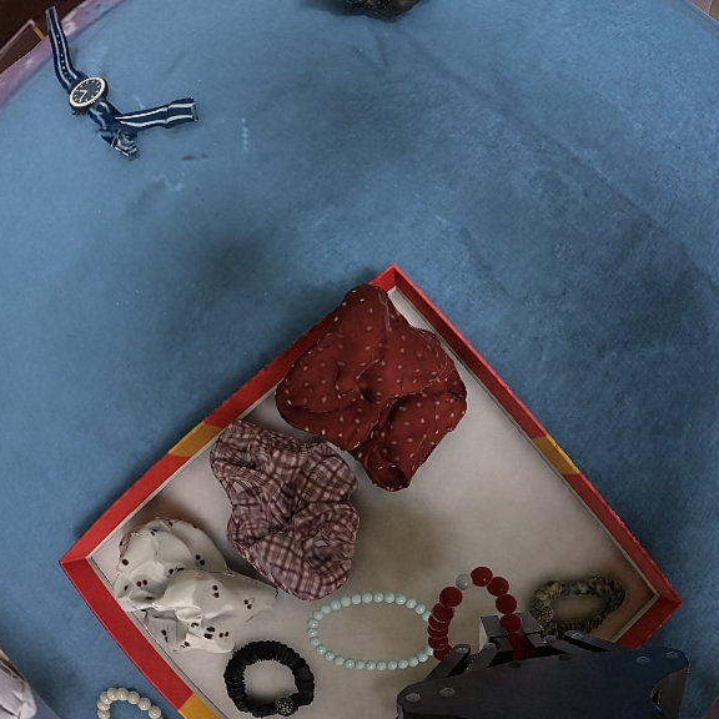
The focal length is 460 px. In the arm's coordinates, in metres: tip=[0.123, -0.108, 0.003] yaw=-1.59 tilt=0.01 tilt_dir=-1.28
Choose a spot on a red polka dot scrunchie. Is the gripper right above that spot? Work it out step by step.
Red polka dot scrunchie: at (390, 401)
Going straight down, the gripper lands at: (474, 579)
Offset right in the image ≈ -0.046 m
Offset up in the image ≈ 0.103 m
Image right, in the arm's axes = (cos(yaw), sin(yaw)) = (cos(-1.59), sin(-1.59)) = (-0.019, -1.000)
Image up, in the arm's axes = (-sin(yaw), cos(yaw)) = (1.000, -0.019)
Move = offset right · image right + offset up · image up = -0.046 · (-0.019, -1.000) + 0.103 · (1.000, -0.019) = (0.104, 0.044) m
New position = tip + move = (0.123, -0.108) + (0.104, 0.044) = (0.227, -0.064) m
Distance to move = √(0.104² + 0.044²) = 0.113 m
Lined up (within 0.02 m)? 0.113 ≥ 0.02, so no
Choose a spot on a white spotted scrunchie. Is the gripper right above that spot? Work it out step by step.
White spotted scrunchie: at (205, 597)
Going straight down, the gripper lands at: (474, 579)
Offset right in the image ≈ -0.139 m
Offset up in the image ≈ 0.004 m
Image right, in the arm's axes = (cos(yaw), sin(yaw)) = (cos(-1.59), sin(-1.59)) = (-0.019, -1.000)
Image up, in the arm's axes = (-sin(yaw), cos(yaw)) = (1.000, -0.019)
Move = offset right · image right + offset up · image up = -0.139 · (-0.019, -1.000) + 0.004 · (1.000, -0.019) = (0.007, 0.139) m
New position = tip + move = (0.123, -0.108) + (0.007, 0.139) = (0.130, 0.031) m
Distance to move = √(0.007² + 0.139²) = 0.139 m
Lined up (within 0.02 m)? 0.139 ≥ 0.02, so no
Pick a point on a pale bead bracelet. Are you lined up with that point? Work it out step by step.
Pale bead bracelet: at (331, 655)
Going straight down, the gripper lands at: (474, 579)
Offset right in the image ≈ -0.083 m
Offset up in the image ≈ -0.046 m
Image right, in the arm's axes = (cos(yaw), sin(yaw)) = (cos(-1.59), sin(-1.59)) = (-0.019, -1.000)
Image up, in the arm's axes = (-sin(yaw), cos(yaw)) = (1.000, -0.019)
Move = offset right · image right + offset up · image up = -0.083 · (-0.019, -1.000) + (-0.046) · (1.000, -0.019) = (-0.044, 0.084) m
New position = tip + move = (0.123, -0.108) + (-0.044, 0.084) = (0.079, -0.024) m
Distance to move = √((-0.044)² + 0.084²) = 0.095 m
Lined up (within 0.02 m)? 0.095 ≥ 0.02, so no
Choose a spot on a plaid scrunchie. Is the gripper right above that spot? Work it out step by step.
Plaid scrunchie: at (267, 523)
Going straight down, the gripper lands at: (474, 579)
Offset right in the image ≈ -0.112 m
Offset up in the image ≈ 0.040 m
Image right, in the arm's axes = (cos(yaw), sin(yaw)) = (cos(-1.59), sin(-1.59)) = (-0.019, -1.000)
Image up, in the arm's axes = (-sin(yaw), cos(yaw)) = (1.000, -0.019)
Move = offset right · image right + offset up · image up = -0.112 · (-0.019, -1.000) + 0.040 · (1.000, -0.019) = (0.042, 0.111) m
New position = tip + move = (0.123, -0.108) + (0.042, 0.111) = (0.165, 0.003) m
Distance to move = √(0.042² + 0.111²) = 0.119 m
Lined up (within 0.02 m)? 0.119 ≥ 0.02, so no
